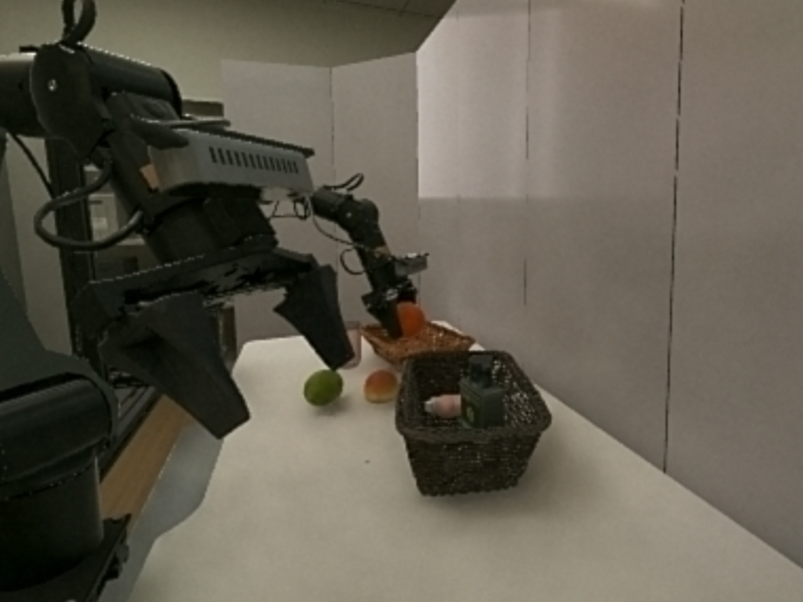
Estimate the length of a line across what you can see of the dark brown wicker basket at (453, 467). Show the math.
True size ≈ 19.3 cm
Opposite edges: (395, 427), (548, 412)
Size in pixels = √((548 - 395)² + (427 - 412)²) = 154 px
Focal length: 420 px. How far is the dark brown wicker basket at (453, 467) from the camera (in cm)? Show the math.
Distance = focal length × true size / size in pixels = 420 × 19.3 / 154 = 52.6 cm
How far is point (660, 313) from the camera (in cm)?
55.3
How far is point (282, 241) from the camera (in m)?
1.772
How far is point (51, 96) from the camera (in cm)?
25.2
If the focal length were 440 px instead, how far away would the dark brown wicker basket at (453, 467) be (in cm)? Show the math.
Distance = focal length × true size / size in pixels = 440 × 19.3 / 154 = 55.1 cm
